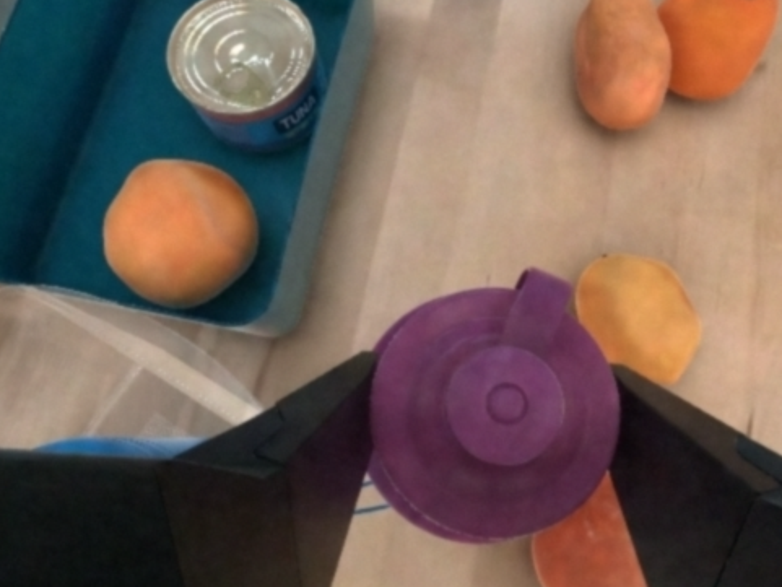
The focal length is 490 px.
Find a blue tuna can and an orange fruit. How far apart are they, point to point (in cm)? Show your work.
Blue tuna can: at (280, 82), depth ≈ 28.7 cm
Orange fruit: at (197, 233), depth ≈ 24.3 cm
Difference across the image ≈ 10.1 cm
Depth difference = 28.7 − 24.3 = 4.4 cm
Total distance = √(difference across the image² + depth difference²) = √(10.1² + 4.4²) = 11.0 cm
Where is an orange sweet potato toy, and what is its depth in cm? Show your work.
Pixel: (639, 54)
Edge pixels: (575, 55), (671, 55)
Apparent size = 671 − 575 = 96 px
True size ≈ 5.9 cm
Distance from the camera = focal length × true size ÷ apparent size = 490 × 5.9 ÷ 96 = 30.1 cm
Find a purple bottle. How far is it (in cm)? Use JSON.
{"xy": [525, 322], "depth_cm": 8.5}
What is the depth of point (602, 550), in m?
0.21
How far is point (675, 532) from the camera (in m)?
0.08
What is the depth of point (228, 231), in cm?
25.3
